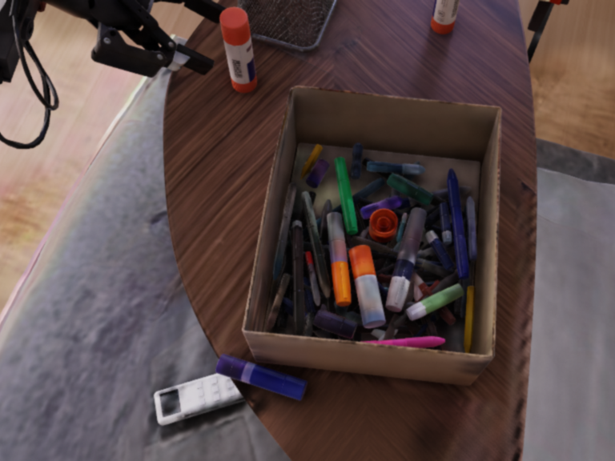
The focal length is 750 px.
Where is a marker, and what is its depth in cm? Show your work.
Location: (416, 232)
Endpoints: (392, 311), (420, 208)
Span in pixels = sqrt((420 - 392)^2 + (311 - 208)^2) = 107 px
Actual span ≈ 10.2 cm
Distance from the camera = focal length * actual span / span in pixels = 750 * 10.2 / 107 = 71.5 cm
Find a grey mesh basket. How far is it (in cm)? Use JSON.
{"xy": [271, 41], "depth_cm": 82.1}
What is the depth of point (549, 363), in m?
1.069
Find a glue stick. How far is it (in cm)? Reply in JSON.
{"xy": [239, 74], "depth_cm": 76.6}
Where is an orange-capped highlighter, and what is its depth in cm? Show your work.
Location: (340, 245)
Endpoints: (333, 212), (344, 306)
Span in pixels = sqrt((344 - 333)^2 + (306 - 212)^2) = 95 px
Actual span ≈ 9.0 cm
Distance from the camera = focal length * actual span / span in pixels = 750 * 9.0 / 95 = 71.1 cm
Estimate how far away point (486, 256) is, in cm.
66.7
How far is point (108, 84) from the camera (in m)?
2.004
